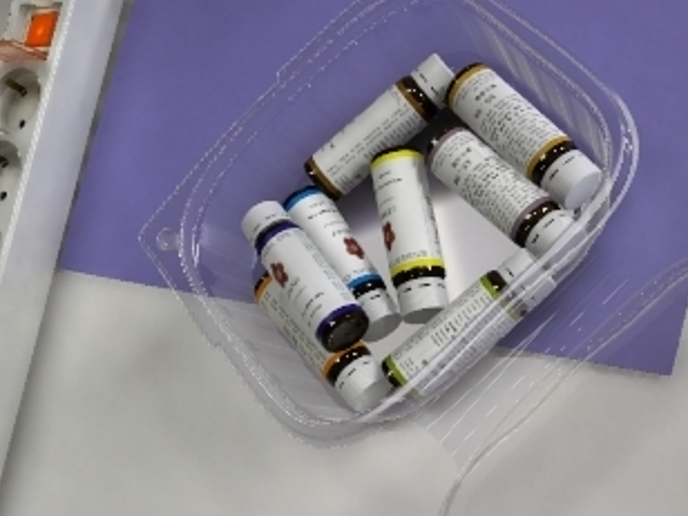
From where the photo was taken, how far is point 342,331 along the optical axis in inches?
20.48

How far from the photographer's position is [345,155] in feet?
1.836

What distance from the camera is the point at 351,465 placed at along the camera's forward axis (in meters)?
0.544

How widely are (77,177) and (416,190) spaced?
21.7cm

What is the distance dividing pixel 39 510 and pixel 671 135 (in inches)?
14.00

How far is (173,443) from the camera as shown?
0.589 meters

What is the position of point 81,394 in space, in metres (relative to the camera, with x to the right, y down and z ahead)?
(-0.137, 0.071, 0.623)

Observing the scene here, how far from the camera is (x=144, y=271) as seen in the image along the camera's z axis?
0.626 metres

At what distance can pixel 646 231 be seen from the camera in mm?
515

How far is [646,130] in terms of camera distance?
1.732 ft

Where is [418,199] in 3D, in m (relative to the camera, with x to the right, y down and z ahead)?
(0.032, -0.025, 0.541)

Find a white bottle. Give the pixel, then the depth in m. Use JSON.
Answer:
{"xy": [465, 94], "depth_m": 0.540}

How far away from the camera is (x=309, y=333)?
54.1 cm
